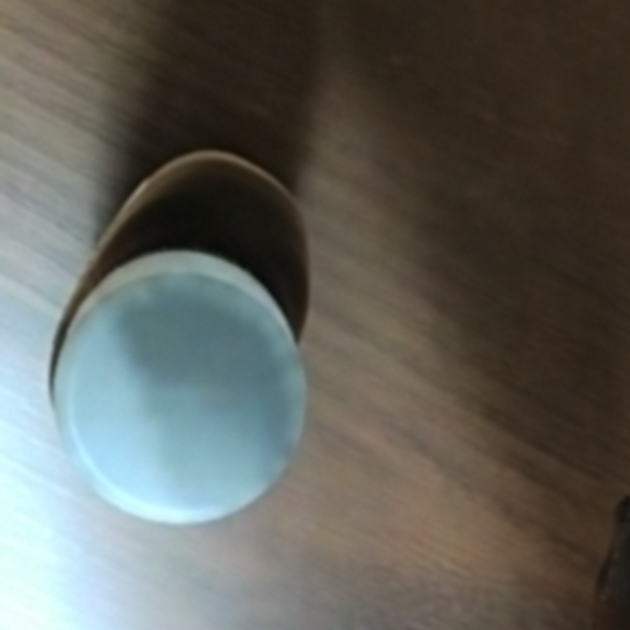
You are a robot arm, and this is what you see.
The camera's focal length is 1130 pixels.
* **camera-nearest of the surface at [603, 621] and the surface at [319, 105]:** surface at [603, 621]
* **distance the surface at [391, 22] to the surface at [518, 381] (mm):** 80
* **depth at the surface at [149, 22] (mm):** 228
* **distance from camera to the surface at [41, 215] (mm):** 232
* **larger camera distance the surface at [391, 22] or the surface at [229, 457]:** surface at [391, 22]
